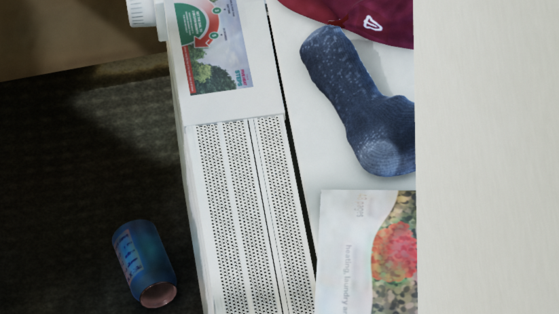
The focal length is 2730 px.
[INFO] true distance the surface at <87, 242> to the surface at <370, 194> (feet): 3
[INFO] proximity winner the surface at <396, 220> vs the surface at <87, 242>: surface at <396, 220>
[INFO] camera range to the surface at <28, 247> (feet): 13
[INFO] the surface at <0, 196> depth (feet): 13
